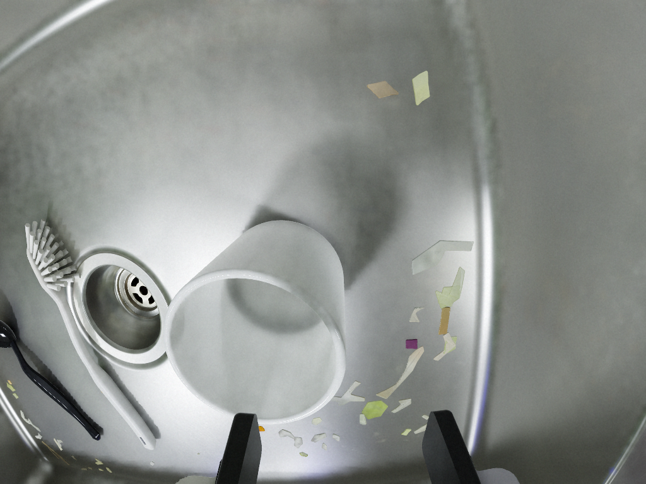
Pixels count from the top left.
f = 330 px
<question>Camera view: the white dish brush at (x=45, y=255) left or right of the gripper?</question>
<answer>Left</answer>
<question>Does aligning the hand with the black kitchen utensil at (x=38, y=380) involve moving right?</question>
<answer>No</answer>
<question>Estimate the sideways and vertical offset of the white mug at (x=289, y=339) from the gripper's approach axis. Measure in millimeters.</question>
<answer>Left 30 millimeters, down 31 millimeters</answer>
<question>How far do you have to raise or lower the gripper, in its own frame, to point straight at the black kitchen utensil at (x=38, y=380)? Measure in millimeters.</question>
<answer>Down 127 millimeters</answer>
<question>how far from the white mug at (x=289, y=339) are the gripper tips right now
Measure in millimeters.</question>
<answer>118 millimeters</answer>
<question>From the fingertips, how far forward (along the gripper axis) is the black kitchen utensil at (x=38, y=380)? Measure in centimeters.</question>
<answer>11.8 centimeters</answer>
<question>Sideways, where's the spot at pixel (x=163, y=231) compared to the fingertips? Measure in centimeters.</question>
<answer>Left 12.7 centimeters</answer>
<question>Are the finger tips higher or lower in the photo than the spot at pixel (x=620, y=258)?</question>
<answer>Lower</answer>
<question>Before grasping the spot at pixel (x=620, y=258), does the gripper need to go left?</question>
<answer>No</answer>
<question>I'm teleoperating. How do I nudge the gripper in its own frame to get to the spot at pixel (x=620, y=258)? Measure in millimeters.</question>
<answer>Right 115 millimeters, up 59 millimeters, forward 7 millimeters</answer>
